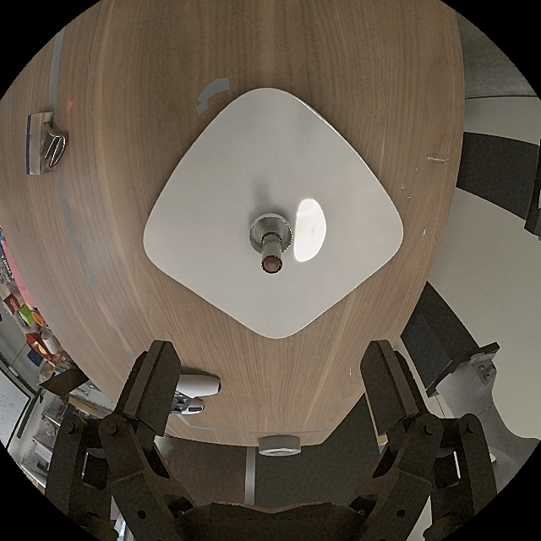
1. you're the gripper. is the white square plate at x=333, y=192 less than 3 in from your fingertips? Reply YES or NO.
NO
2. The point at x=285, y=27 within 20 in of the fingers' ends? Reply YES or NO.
YES
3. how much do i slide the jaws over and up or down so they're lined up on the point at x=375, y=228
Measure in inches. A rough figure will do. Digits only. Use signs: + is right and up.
+4, +0
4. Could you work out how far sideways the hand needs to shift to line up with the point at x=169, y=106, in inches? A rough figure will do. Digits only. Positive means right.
-4
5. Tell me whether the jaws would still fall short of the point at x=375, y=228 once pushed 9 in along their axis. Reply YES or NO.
NO
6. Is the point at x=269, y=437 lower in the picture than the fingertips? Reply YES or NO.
YES
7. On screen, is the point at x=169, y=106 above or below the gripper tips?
above
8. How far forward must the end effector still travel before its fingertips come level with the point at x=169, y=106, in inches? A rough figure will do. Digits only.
5
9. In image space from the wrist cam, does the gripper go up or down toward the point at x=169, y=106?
up
